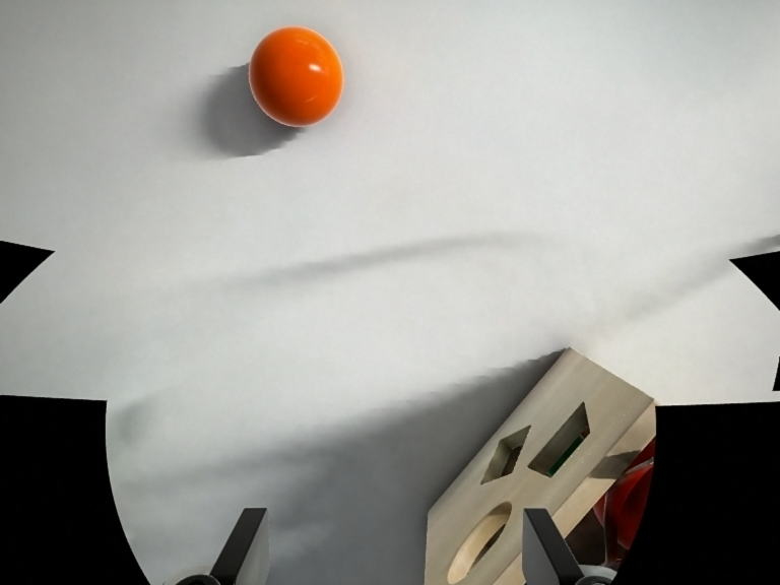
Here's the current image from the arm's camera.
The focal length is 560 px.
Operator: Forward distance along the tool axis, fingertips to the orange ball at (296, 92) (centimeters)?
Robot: 13.1
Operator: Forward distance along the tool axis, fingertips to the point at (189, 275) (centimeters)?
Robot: 17.9
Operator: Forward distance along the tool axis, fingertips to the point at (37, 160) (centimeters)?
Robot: 18.4
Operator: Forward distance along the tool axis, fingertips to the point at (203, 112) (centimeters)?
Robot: 18.0
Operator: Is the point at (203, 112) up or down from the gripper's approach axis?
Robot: up
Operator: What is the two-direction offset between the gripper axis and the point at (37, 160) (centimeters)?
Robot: left 22.3, up 14.0
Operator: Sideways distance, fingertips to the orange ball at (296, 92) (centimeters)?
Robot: left 5.1
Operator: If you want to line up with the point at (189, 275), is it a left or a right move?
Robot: left
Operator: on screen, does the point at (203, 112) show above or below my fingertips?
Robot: above
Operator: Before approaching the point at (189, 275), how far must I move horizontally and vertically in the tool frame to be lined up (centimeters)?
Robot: left 12.8, up 6.8
